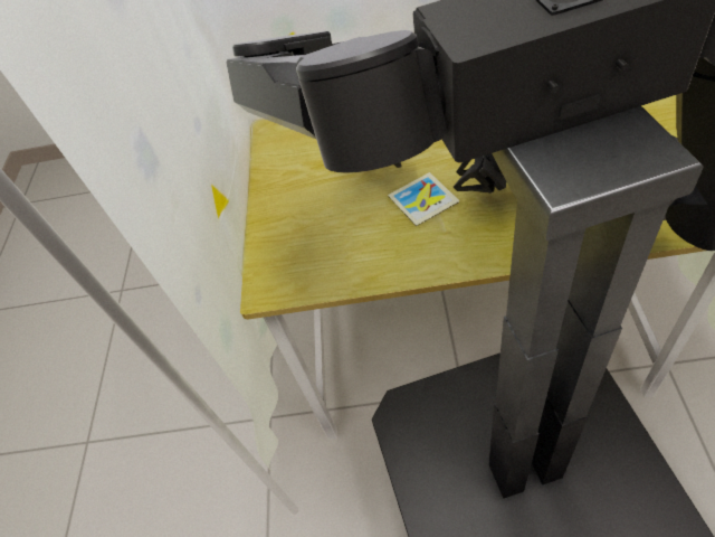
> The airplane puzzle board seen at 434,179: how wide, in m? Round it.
about 0.1 m
